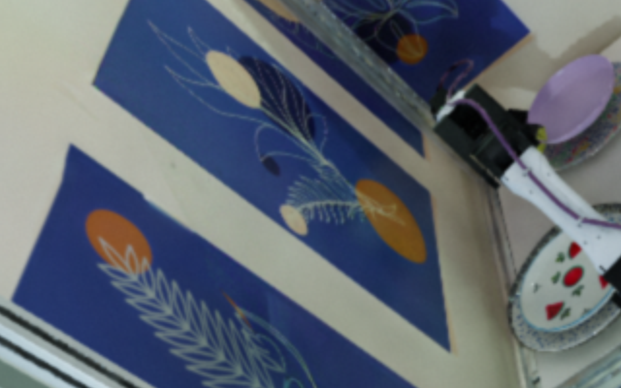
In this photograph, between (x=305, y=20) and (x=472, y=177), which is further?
(x=472, y=177)

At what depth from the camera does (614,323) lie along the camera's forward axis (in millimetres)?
1373

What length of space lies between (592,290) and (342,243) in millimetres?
381

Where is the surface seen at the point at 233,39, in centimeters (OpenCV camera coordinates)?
(-11.4, -23.8, 154.7)

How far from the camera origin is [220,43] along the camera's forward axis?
150.3cm

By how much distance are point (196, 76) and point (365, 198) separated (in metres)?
0.330

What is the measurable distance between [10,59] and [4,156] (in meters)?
0.152

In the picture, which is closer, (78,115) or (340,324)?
(78,115)

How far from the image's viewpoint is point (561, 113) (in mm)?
1771

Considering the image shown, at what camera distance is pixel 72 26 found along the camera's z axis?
1231 mm

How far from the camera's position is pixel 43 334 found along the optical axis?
885mm

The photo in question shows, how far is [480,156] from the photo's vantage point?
1307 millimetres

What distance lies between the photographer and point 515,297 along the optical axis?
5.089 feet

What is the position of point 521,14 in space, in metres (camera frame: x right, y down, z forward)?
(0.400, -0.344, 1.829)

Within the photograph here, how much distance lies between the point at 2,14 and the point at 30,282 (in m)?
0.369

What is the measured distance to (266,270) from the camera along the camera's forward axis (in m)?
1.198

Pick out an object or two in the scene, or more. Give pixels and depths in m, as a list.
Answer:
- light purple plate [563,115]: 1.762 m

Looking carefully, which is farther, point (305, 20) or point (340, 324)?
point (305, 20)
